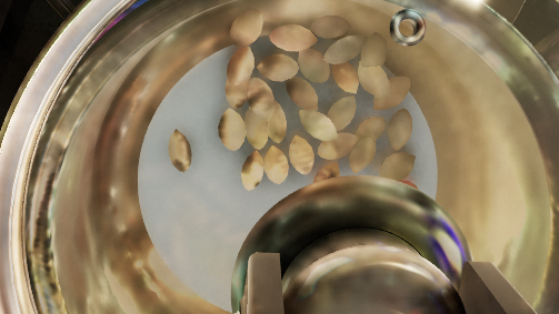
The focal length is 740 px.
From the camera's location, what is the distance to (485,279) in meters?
0.156

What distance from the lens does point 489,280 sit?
15.5 centimetres

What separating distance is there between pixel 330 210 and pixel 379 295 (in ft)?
0.091

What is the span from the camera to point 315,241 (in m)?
0.175

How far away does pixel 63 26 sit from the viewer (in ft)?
0.589

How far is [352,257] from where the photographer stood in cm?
15.4

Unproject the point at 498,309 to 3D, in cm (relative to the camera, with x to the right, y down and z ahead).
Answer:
(4.2, 3.0, 14.5)

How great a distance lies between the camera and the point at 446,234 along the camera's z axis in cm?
17.8

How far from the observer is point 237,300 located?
0.181 meters

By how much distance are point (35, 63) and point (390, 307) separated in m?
0.103

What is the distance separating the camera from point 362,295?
0.503ft

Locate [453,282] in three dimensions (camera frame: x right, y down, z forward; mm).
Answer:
(42, 30, 180)

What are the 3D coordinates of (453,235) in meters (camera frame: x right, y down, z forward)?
(0.042, 0.019, 0.179)

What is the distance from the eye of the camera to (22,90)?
0.599 feet
